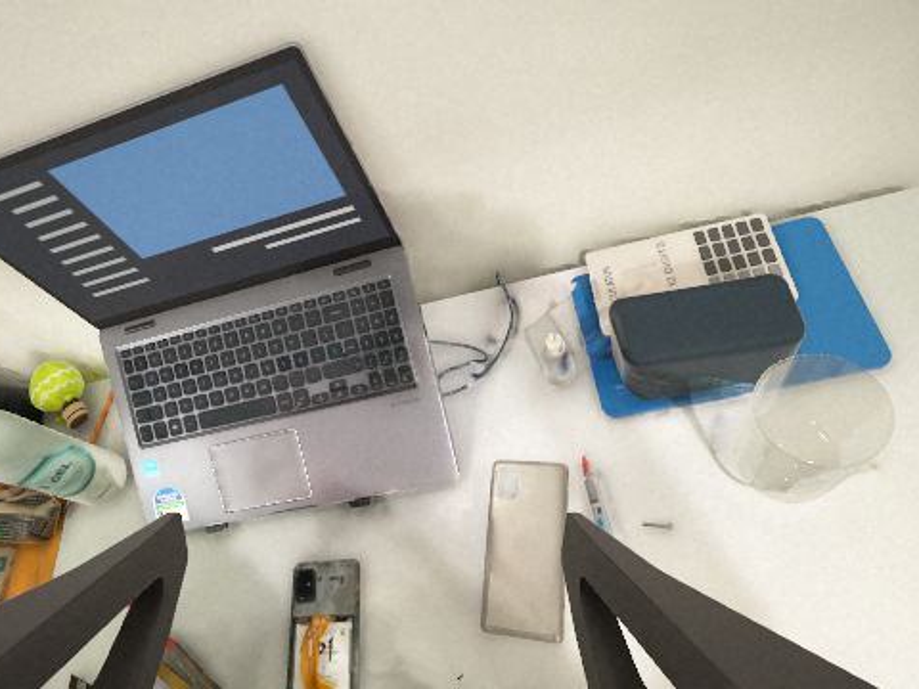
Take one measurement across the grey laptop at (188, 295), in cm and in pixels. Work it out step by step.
Physical size: about 41.0 cm
Edges: (116, 109), (273, 514)
Size in the image = sqrt((273 - 116)^2 + (514 - 109)^2) = 434 px
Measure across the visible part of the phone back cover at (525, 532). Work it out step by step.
Physical size: about 15.5 cm
Edges: (522, 638), (528, 461)
Size in the image = sqrt((528 - 522)^2 + (638 - 461)^2) = 177 px
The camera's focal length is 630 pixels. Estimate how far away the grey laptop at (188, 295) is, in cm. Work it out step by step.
Depth = focal length * physical size / size in the image = 630 * 41.0 / 434 = 59.5 cm
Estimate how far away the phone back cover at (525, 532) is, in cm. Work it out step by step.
Depth = focal length * physical size / size in the image = 630 * 15.5 / 177 = 55.2 cm
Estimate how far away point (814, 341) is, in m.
0.558
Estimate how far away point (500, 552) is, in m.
0.573
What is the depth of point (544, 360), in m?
0.577
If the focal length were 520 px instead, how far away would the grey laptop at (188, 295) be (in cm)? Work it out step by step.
Depth = focal length * physical size / size in the image = 520 * 41.0 / 434 = 49.1 cm
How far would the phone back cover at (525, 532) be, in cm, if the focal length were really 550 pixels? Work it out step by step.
Depth = focal length * physical size / size in the image = 550 * 15.5 / 177 = 48.2 cm
